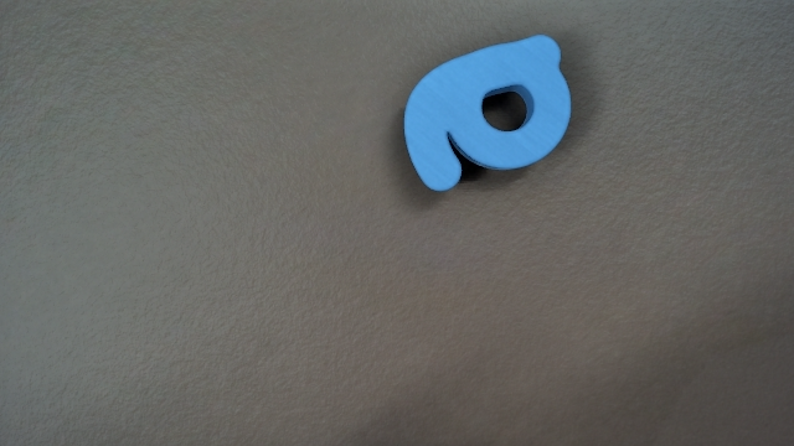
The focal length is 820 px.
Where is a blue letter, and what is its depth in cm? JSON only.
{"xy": [450, 105], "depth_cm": 14.9}
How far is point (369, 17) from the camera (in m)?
0.160
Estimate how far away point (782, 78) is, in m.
0.158
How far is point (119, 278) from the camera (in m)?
0.164
